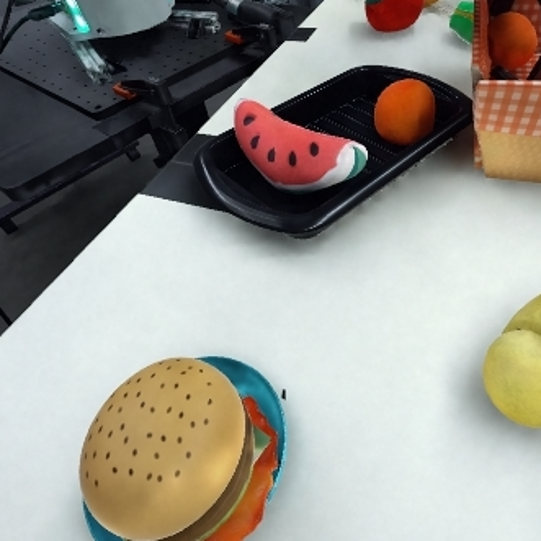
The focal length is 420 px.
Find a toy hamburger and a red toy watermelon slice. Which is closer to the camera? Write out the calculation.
Toy hamburger: pixel (172, 440), depth ≈ 15.4 cm
Red toy watermelon slice: pixel (312, 156), depth ≈ 30.0 cm
Comparison: 15.4 < 30.0
Closer to the camera: toy hamburger
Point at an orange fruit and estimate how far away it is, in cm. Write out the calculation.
Location: (517, 33)
Edge pixels: (508, 13), (516, 68)
Size in the image = √((516 - 508)² + (68 - 13)²) = 56 px
Real size ≈ 5.4 cm
Distance from the camera = focal length × real size / size in the image = 420 × 5.4 / 56 = 40.5 cm
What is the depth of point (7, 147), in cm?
52.3
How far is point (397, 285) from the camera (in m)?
0.283
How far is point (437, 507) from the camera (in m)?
0.194
